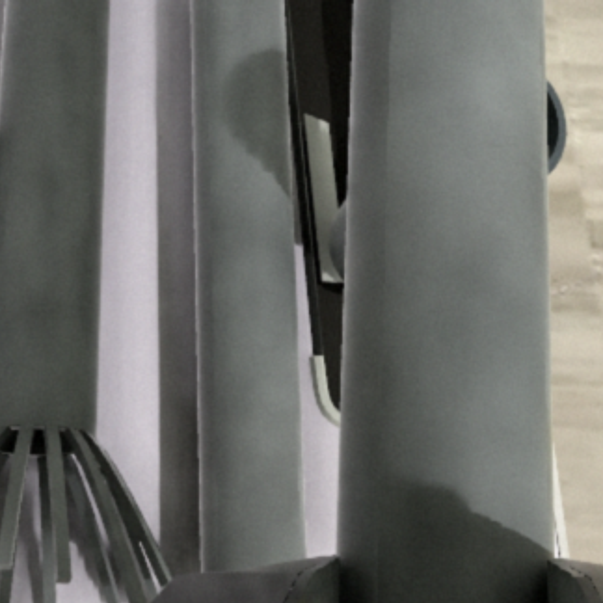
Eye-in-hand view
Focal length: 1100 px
Prompt: Estimate the gripper-frame move that brings the fingertips to the gray pipe located at (239, 451). [inches] No need to be exact.
Response: Left by 2 inches, up by 0 inches, forward by 4 inches

Prompt: I need the offset from my fingertips to the gray fringed cylinder located at (17, 369) along my own left/right, up/down and forward/back axes. [inches] No need to be exact.
Response: Left by 3 inches, up by 1 inch, forward by 3 inches

